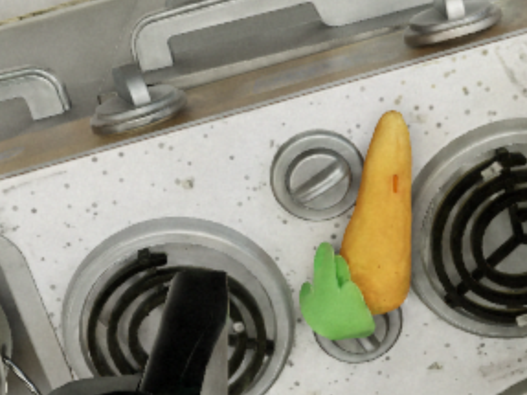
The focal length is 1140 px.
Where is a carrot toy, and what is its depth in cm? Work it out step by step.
Location: (336, 289)
Endpoints: (330, 339), (413, 164)
Size in pixels = √((413 - 330)² + (339 - 164)²) = 194 px
True size ≈ 11.0 cm
Depth = focal length × true size / size in pixels = 1140 × 11.0 / 194 = 64.6 cm
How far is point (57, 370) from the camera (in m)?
0.675
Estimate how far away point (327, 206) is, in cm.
63.6
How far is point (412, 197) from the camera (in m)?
0.641
